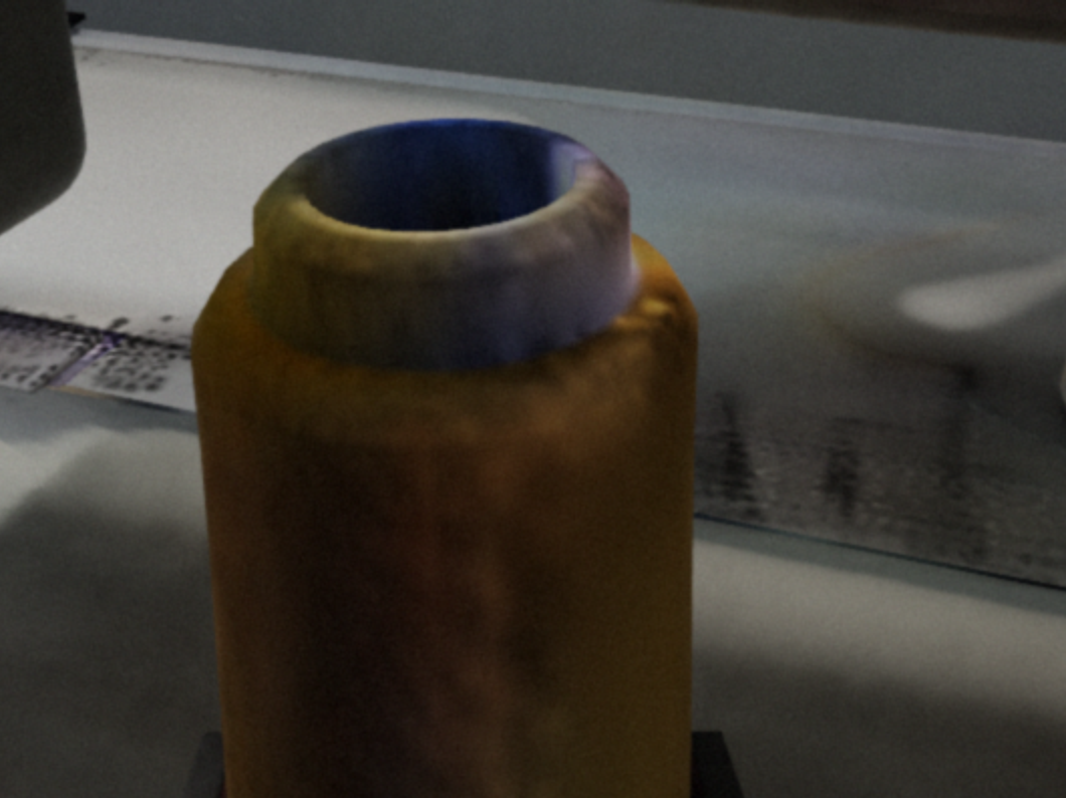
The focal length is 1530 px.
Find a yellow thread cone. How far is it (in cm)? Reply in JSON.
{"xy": [395, 344], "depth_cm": 10.7}
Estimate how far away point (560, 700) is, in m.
0.118
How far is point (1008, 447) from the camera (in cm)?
31.2
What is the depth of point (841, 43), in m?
0.753
